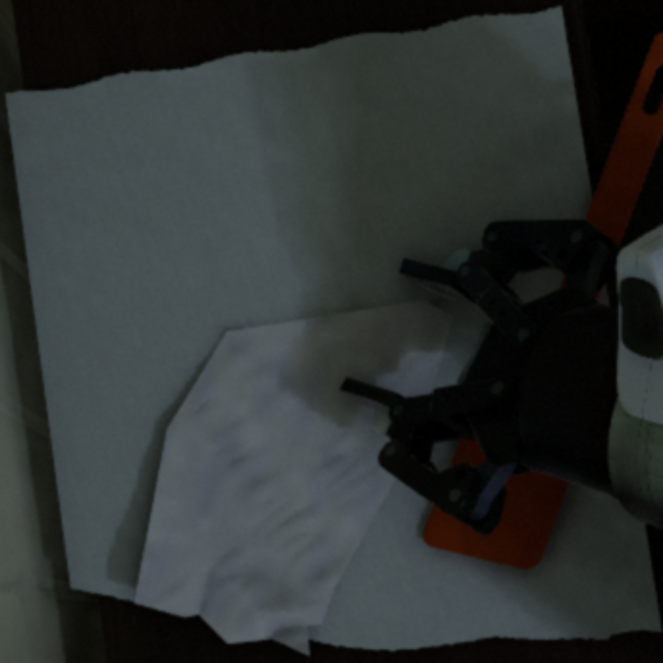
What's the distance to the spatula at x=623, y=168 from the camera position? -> 1.037 metres
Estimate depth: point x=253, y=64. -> 1.056 metres
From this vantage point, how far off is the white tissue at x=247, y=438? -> 1.027 metres
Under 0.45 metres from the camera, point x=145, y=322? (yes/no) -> No
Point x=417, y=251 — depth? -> 1.041 metres
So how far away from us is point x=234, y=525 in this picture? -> 1.022 metres
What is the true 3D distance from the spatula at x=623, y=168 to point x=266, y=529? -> 0.239 metres
